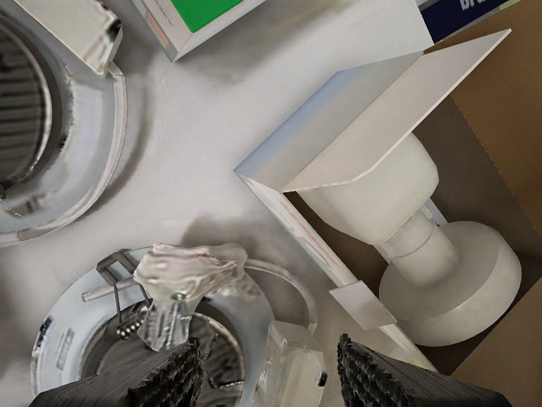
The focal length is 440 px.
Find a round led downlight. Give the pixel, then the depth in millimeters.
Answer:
[253, 263], 215 millimeters

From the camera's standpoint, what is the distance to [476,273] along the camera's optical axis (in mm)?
200

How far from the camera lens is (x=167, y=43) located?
0.590ft

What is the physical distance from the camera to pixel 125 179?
0.21 m

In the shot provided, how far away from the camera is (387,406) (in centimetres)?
10.2

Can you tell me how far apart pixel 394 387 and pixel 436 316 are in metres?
0.11

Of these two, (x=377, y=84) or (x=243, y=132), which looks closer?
(x=377, y=84)

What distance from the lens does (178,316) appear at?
0.19 metres

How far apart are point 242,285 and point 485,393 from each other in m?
0.15

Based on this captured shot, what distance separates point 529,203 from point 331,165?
10.2 cm

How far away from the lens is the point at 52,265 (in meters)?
0.20

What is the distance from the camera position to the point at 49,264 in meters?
0.20

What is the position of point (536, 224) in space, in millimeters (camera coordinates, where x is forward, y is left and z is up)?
(191, -114, -9)

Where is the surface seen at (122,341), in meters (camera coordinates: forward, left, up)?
(0.195, 0.066, -0.061)

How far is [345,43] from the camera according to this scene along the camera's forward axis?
0.751ft

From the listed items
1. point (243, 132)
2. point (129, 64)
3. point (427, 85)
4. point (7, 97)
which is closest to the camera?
point (427, 85)

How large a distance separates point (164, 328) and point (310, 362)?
0.239 feet

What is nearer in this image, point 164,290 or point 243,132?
point 164,290
